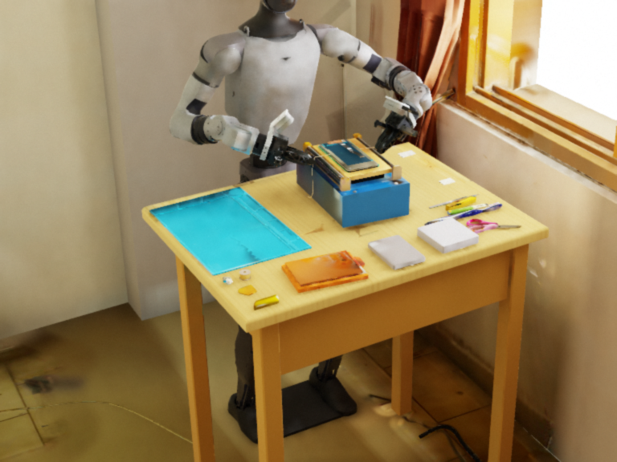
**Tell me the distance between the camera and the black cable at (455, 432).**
about 2.91 m

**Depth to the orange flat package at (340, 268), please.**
about 2.19 m

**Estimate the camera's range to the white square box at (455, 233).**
about 2.30 m

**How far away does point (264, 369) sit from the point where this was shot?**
about 2.16 m

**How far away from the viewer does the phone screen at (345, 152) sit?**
about 2.44 m

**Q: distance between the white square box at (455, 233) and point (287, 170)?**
about 0.58 m

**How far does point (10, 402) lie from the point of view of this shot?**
about 3.09 m

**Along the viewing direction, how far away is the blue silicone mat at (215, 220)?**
about 2.42 m

